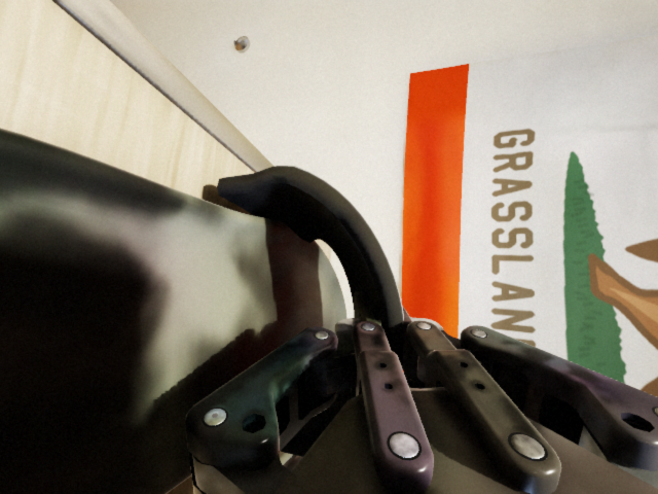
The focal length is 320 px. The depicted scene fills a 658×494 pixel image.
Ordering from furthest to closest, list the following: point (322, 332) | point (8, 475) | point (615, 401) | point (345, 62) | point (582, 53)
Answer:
1. point (345, 62)
2. point (582, 53)
3. point (322, 332)
4. point (615, 401)
5. point (8, 475)

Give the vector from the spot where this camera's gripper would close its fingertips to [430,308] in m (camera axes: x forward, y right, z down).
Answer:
(0.529, 0.193, 0.100)

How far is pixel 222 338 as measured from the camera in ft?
0.413

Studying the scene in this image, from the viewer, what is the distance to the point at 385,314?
0.131 m

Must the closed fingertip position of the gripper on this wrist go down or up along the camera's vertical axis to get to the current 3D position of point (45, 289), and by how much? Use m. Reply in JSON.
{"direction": "up", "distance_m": 0.023}

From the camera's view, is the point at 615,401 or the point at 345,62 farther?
the point at 345,62

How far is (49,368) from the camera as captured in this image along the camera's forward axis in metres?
0.066

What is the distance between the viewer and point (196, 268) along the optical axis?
0.112 meters

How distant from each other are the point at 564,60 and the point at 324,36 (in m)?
0.603

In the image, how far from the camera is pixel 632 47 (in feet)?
2.249

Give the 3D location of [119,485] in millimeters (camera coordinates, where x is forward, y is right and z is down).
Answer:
(78, -53, 60)

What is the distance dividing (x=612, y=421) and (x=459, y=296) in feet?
2.110

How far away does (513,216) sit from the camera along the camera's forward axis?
689 mm

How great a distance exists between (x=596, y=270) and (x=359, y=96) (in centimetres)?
65.9

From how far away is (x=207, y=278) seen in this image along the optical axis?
0.385 feet

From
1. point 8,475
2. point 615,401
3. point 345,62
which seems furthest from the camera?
point 345,62

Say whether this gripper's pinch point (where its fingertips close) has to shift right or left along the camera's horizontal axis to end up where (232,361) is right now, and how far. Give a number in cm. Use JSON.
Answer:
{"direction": "left", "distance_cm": 6.4}

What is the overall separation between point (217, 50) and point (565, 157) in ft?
3.447

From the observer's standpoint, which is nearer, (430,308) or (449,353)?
(449,353)

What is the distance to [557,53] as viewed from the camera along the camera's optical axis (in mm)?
727

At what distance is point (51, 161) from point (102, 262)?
0.086 feet

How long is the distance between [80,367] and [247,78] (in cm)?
109.0

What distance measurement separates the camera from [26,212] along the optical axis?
6.2cm

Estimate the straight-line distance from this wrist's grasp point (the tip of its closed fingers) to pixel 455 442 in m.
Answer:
0.095

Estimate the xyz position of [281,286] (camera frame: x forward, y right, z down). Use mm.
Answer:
(181, -28, 23)

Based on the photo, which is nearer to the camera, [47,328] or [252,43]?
[47,328]

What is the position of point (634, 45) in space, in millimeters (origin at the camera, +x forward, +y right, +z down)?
(685, 623, -411)
